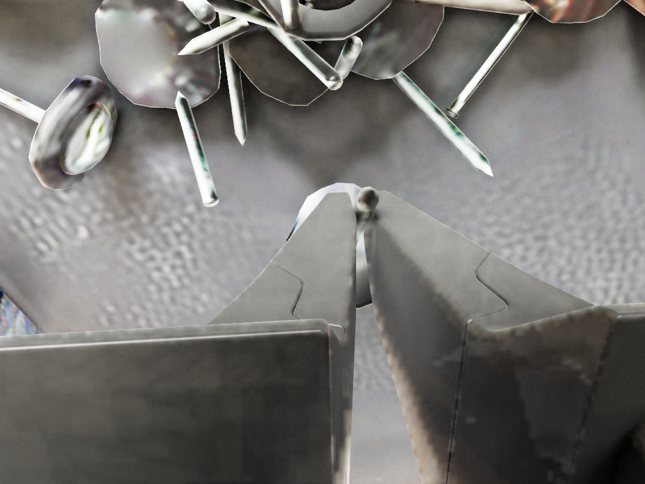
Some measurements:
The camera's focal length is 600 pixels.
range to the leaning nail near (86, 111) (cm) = 13.4
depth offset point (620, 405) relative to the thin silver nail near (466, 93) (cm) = -10.9
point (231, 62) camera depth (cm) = 13.5
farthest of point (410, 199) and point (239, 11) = point (410, 199)
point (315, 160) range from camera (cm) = 16.2
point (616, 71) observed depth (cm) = 15.3
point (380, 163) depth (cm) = 16.3
